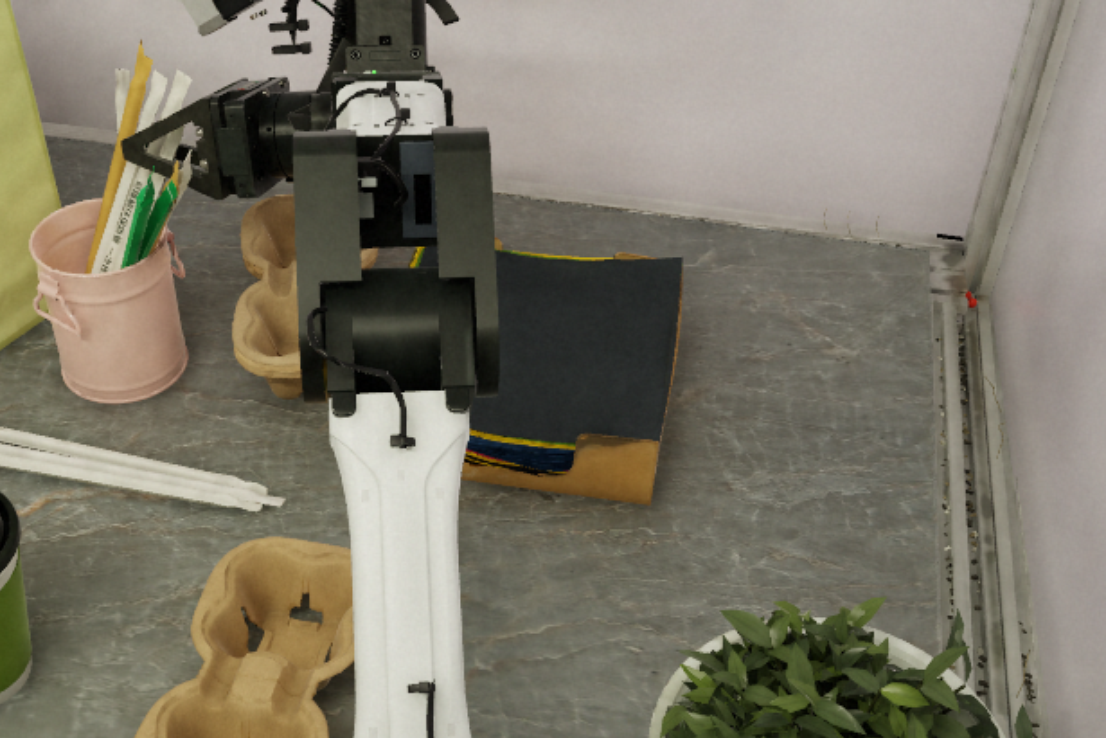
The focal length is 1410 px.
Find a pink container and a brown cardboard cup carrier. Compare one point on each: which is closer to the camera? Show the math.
Pink container: pixel (128, 362), depth ≈ 100.4 cm
Brown cardboard cup carrier: pixel (240, 693), depth ≈ 78.1 cm
Comparison: 78.1 < 100.4
Closer: brown cardboard cup carrier
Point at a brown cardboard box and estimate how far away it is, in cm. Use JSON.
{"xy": [596, 465], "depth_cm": 94.1}
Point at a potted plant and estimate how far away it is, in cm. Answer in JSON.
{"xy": [749, 688], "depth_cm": 61.8}
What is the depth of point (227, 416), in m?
1.018
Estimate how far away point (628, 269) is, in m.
1.060
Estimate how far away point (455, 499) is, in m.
0.625
